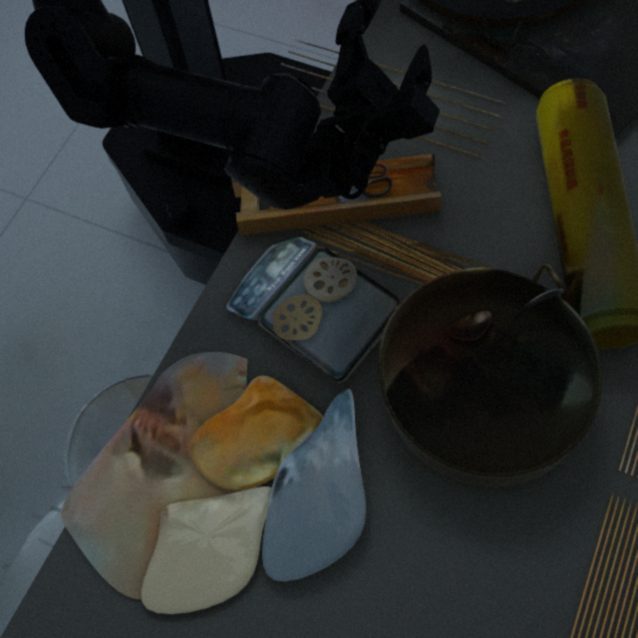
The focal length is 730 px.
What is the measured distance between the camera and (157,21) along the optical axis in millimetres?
1383

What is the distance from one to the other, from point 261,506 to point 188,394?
0.20 metres

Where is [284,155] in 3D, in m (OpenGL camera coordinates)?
(-0.038, 0.179, -0.795)

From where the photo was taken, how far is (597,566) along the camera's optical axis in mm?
931

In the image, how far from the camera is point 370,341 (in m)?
1.03

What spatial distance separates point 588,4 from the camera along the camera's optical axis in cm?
128.9

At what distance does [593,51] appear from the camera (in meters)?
1.25

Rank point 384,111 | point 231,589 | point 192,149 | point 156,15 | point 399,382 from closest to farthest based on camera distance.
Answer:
point 384,111
point 231,589
point 399,382
point 156,15
point 192,149

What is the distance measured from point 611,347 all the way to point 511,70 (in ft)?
1.69

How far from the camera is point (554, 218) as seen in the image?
3.538ft

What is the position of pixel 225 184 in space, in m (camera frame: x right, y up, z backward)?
(-0.222, 0.319, -1.734)

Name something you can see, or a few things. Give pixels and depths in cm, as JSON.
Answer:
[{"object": "cream packet", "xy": [183, 579], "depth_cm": 93.2}, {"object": "grey digital scale", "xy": [366, 309], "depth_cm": 105.2}, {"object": "dark brown pan", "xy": [488, 368], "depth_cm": 99.2}]

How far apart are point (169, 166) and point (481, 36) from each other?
2.694 ft

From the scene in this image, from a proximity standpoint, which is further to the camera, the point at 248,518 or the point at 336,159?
the point at 248,518

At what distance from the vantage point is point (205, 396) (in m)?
1.05

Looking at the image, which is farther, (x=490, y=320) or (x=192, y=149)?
(x=192, y=149)

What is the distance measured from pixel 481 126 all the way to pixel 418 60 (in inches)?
10.92

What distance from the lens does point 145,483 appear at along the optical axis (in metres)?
0.99
